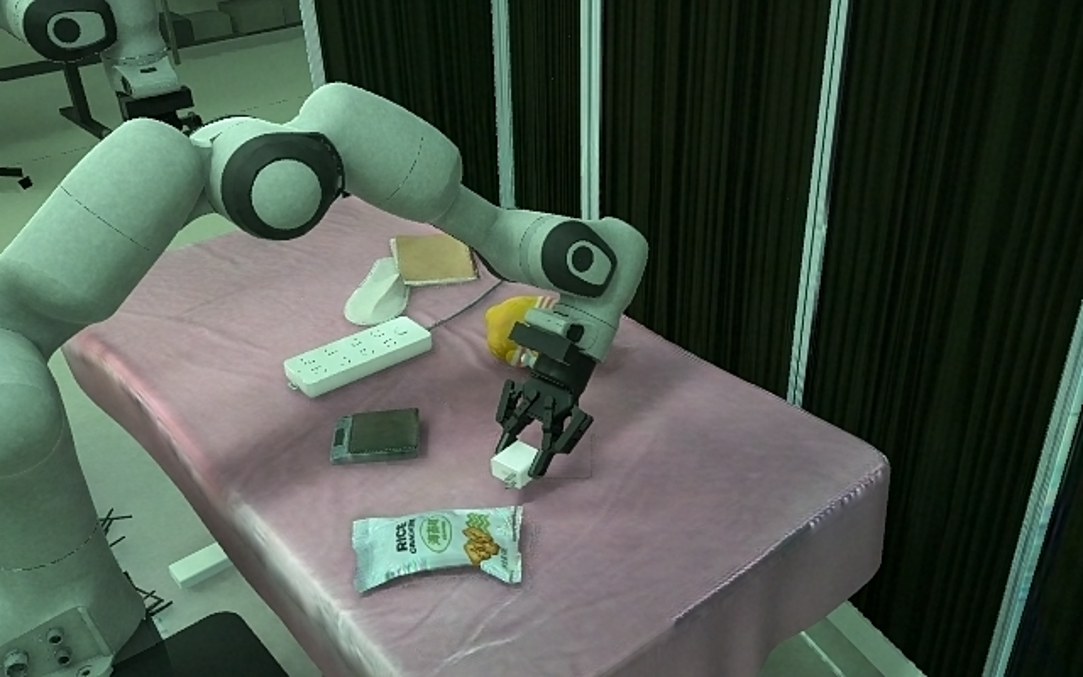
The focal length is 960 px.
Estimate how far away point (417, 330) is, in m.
1.606
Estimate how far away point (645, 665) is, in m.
1.055
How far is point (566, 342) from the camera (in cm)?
118.0
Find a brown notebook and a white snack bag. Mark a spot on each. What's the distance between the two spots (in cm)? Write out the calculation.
Brown notebook: at (418, 251), depth ≈ 192.4 cm
White snack bag: at (488, 549), depth ≈ 115.0 cm
Gap across the image ≈ 46.3 cm
Depth gap = 192.4 − 115.0 = 77.4 cm
Distance = √(gap across the image² + depth gap²) = √(46.3² + 77.4²) = 90.2 cm
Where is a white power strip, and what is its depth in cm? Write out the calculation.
Pixel: (324, 376)
Edge pixels: (289, 383), (429, 327)
Apparent size = √((429 − 289)² + (383 − 327)²) = 151 px
Physical size ≈ 25.3 cm
Distance = focal length × physical size ÷ apparent size = 960 × 25.3 ÷ 151 = 160.8 cm
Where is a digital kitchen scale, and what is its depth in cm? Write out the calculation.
Pixel: (374, 434)
Edge pixels: (333, 440), (419, 433)
Apparent size = √((419 − 333)² + (440 − 433)²) = 86 px
Physical size ≈ 12.5 cm
Distance = focal length × physical size ÷ apparent size = 960 × 12.5 ÷ 86 = 139.5 cm
